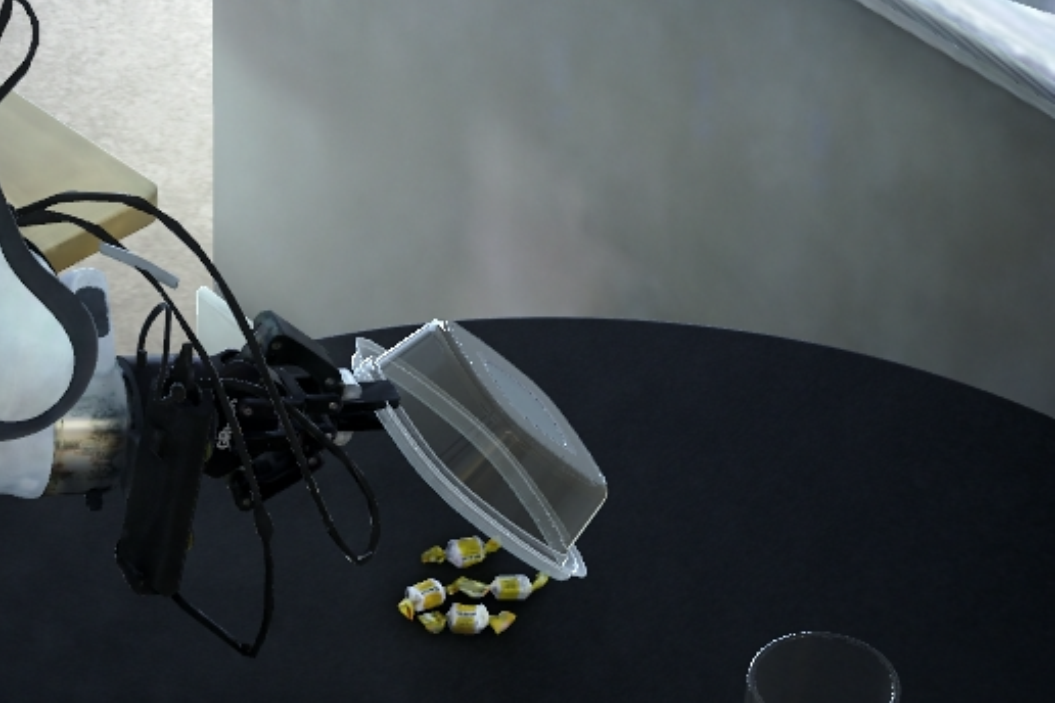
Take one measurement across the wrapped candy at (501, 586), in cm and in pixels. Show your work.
Physical span ≈ 5.2 cm
Endpoints: (460, 589), (541, 585)
Apparent span = √((541 − 460)² + (589 − 585)²) = 81 px
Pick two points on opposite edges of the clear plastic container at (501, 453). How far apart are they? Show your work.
Physical span ≈ 16.3 cm
Endpoints: (394, 346), (581, 533)
Apparent span = √((581 − 394)² + (533 − 346)²) = 264 px
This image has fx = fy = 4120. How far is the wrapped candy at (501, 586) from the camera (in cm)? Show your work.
Depth = focal length × physical span ÷ apparent span = 4120 × 5.2 ÷ 81 = 264.5 cm
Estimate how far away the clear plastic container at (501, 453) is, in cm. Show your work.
Depth = focal length × physical span ÷ apparent span = 4120 × 16.3 ÷ 264 = 254.4 cm
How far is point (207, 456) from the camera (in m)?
2.37
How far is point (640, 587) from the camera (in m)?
2.63
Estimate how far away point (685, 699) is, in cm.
254.6
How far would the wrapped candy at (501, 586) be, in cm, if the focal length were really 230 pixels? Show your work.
Depth = focal length × physical span ÷ apparent span = 230 × 5.2 ÷ 81 = 14.8 cm
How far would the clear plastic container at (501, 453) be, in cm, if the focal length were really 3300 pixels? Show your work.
Depth = focal length × physical span ÷ apparent span = 3300 × 16.3 ÷ 264 = 203.8 cm
